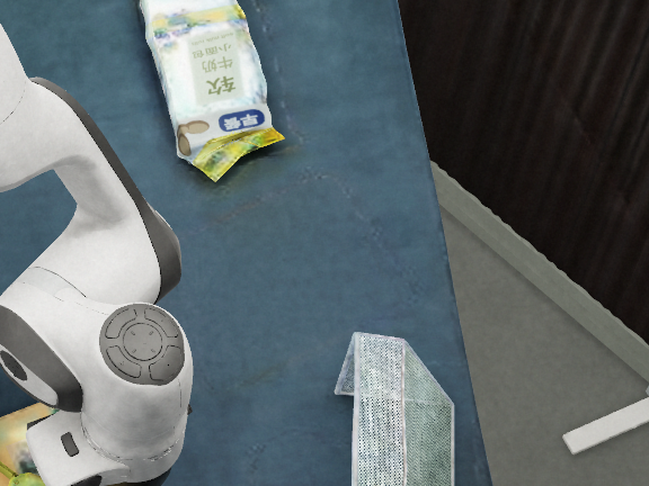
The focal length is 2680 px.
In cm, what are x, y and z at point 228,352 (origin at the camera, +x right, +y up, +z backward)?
(-9.0, -10.3, -251.4)

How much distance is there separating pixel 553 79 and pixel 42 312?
42.30 inches

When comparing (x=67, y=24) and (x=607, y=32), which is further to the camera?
(x=607, y=32)

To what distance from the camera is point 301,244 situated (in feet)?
8.464

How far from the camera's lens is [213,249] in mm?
2567

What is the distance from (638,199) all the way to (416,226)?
582mm

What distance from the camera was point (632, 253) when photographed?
3.202 meters

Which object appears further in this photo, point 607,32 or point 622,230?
point 622,230

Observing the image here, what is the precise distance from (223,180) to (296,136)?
9.0cm

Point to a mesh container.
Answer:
(402, 397)

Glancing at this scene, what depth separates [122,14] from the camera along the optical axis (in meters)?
2.689

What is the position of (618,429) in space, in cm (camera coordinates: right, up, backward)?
(36.4, -23.1, -333.3)

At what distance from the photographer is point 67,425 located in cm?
223.9

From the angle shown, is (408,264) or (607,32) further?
(607,32)

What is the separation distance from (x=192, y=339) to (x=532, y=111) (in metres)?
0.783

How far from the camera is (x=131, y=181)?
7.150ft

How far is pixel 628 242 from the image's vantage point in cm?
319.2

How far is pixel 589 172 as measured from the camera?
3157 mm
